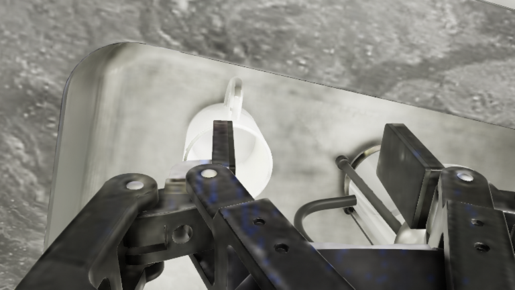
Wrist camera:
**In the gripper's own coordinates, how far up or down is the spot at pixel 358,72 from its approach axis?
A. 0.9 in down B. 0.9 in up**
A. 0.9 in down

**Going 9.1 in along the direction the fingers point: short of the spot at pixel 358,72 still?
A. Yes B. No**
B. No

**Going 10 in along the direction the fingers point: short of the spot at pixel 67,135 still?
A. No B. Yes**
A. No

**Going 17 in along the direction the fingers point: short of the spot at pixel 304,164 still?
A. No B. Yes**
A. No

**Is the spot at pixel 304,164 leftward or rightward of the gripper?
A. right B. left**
A. right

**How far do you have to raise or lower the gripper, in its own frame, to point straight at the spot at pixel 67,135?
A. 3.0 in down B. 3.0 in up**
A. 3.0 in down

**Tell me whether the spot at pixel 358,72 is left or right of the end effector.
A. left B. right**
B. right

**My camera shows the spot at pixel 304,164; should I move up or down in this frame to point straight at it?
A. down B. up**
A. down

